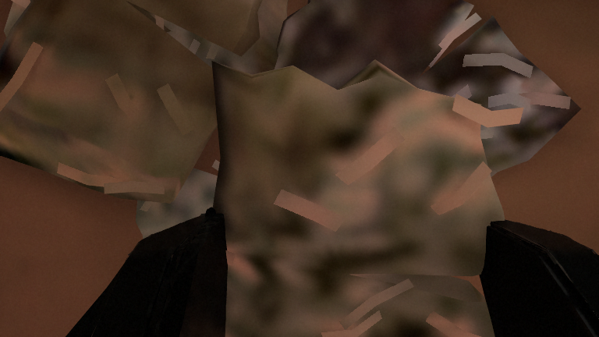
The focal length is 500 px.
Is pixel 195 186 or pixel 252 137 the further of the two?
pixel 195 186

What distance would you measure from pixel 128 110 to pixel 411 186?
0.209 feet

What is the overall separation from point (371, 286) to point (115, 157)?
0.066 m

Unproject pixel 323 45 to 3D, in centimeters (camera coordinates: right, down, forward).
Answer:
(0.6, -3.0, 12.3)

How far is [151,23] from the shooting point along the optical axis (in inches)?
4.35

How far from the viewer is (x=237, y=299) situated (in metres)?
0.101

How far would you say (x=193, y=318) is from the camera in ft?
0.221

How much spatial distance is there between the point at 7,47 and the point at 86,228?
2.08 inches

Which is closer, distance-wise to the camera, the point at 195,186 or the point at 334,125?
the point at 334,125

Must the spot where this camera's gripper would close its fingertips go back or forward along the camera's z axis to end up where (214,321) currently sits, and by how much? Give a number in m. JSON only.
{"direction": "back", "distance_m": 0.023}

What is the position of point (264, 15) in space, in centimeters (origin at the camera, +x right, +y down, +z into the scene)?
(-0.9, -3.8, 12.6)

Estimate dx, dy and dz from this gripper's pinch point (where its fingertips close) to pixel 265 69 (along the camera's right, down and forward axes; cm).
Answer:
(-1.8, -3.6, 2.4)

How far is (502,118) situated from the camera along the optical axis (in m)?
0.089

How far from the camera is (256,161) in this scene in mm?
95

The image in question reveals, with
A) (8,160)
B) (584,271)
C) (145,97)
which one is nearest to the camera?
(584,271)

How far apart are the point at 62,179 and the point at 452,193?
10.6 cm

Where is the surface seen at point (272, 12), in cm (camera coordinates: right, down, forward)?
(-0.7, -3.9, 12.7)

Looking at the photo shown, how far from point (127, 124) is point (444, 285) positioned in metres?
0.079

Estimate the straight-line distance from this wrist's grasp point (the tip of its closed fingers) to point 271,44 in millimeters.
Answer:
52

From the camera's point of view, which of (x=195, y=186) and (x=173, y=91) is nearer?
(x=173, y=91)

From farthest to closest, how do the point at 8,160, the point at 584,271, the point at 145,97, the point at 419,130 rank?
the point at 8,160, the point at 145,97, the point at 419,130, the point at 584,271

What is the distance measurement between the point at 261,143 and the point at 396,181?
26 millimetres

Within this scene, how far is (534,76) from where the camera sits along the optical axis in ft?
0.437

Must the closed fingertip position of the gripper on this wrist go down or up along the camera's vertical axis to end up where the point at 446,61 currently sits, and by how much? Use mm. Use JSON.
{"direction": "up", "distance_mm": 38}

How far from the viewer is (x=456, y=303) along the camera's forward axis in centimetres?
9.7

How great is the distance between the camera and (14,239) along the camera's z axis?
143mm

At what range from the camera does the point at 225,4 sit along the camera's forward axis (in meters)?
0.109
